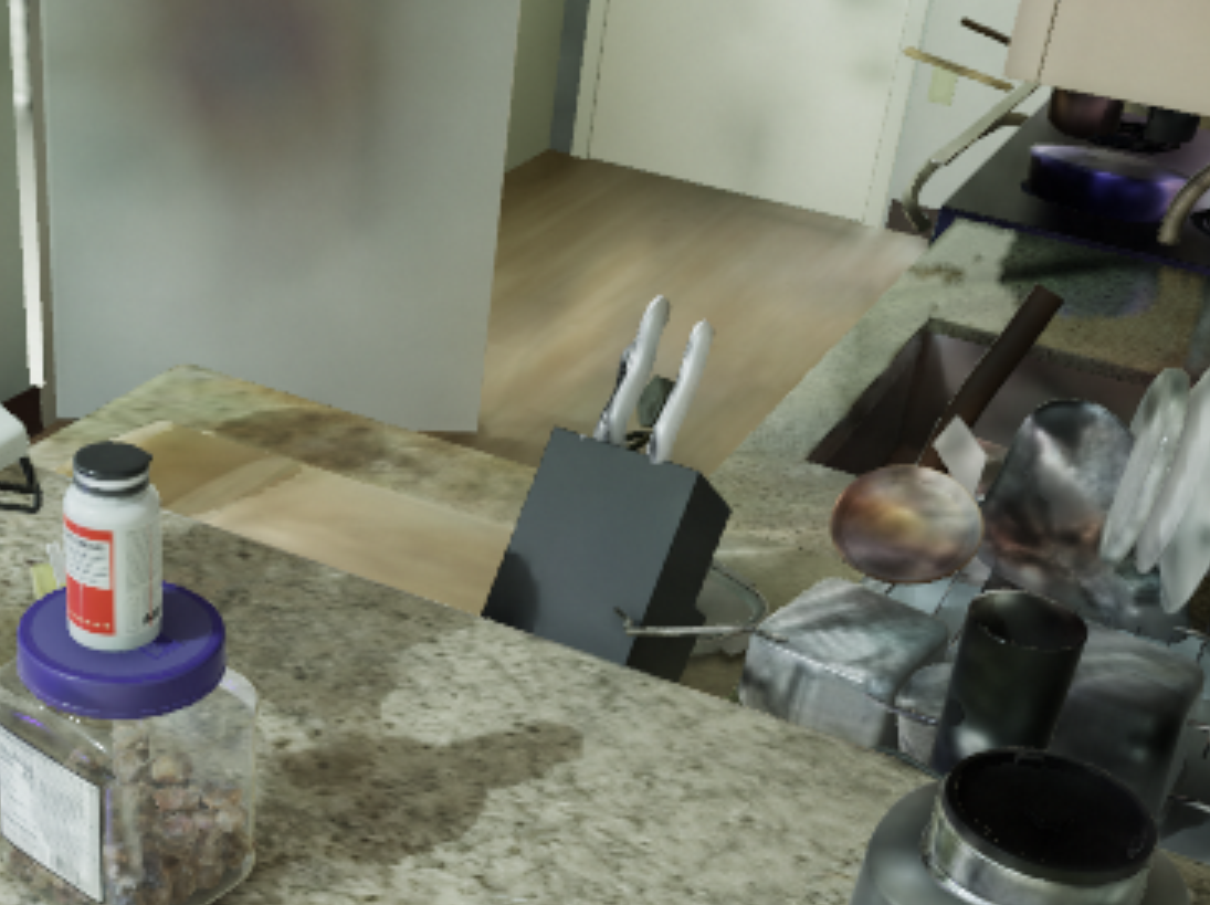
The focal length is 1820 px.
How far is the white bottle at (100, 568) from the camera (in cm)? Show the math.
Actual size ≈ 5.0 cm
Endpoints: (66, 568), (162, 568)
Apparent size = 162 - 66 = 96 px
Distance = focal length · actual size / apparent size = 1820 · 5.0 / 96 = 94.8 cm
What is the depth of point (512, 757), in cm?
123.5
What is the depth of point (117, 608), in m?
0.971
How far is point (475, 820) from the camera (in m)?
1.174
